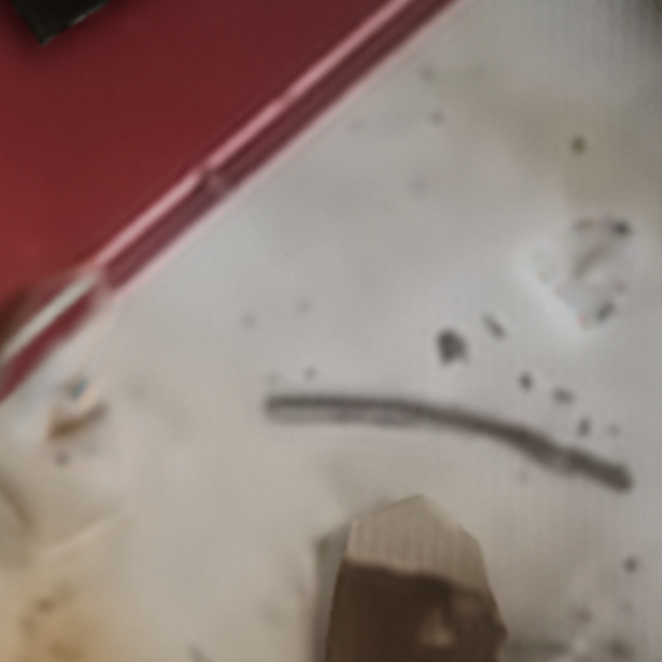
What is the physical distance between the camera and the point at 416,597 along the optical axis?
12.6 centimetres

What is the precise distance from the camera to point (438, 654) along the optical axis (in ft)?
0.41

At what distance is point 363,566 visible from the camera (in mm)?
127

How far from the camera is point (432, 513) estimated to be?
0.416 ft

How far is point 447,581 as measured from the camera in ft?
0.41

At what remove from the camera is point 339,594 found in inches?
4.98
